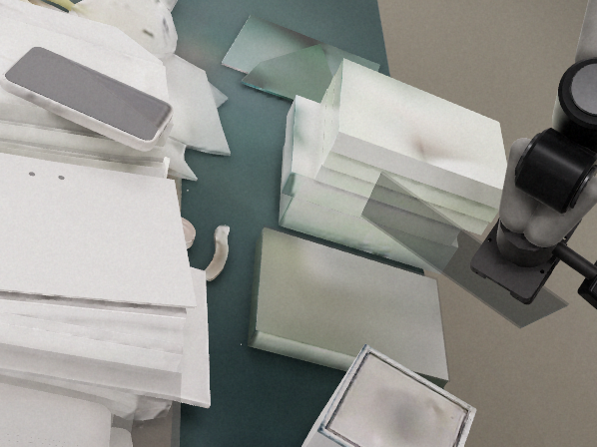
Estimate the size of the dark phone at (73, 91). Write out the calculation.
True size ≈ 15.4 cm
Edge pixels: (13, 64), (163, 131)
Size in pixels = √((163 − 13)² + (131 − 64)²) = 164 px
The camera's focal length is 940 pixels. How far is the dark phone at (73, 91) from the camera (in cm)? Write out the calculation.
Depth = focal length × true size ÷ size in pixels = 940 × 15.4 ÷ 164 = 88.3 cm
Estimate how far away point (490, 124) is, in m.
1.266
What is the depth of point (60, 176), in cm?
88.4
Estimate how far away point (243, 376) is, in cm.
99.1
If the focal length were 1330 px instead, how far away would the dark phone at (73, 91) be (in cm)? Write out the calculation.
Depth = focal length × true size ÷ size in pixels = 1330 × 15.4 ÷ 164 = 124.9 cm
